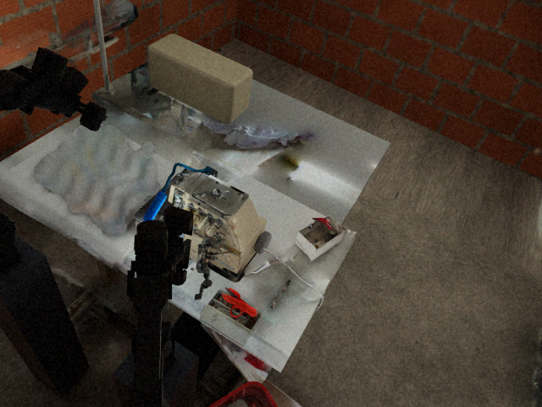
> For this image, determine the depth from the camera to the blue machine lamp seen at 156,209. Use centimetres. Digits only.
102.3
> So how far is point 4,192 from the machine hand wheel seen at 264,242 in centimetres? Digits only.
79.3
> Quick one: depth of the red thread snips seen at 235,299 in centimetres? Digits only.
112.0
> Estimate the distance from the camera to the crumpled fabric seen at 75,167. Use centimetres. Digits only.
134.9
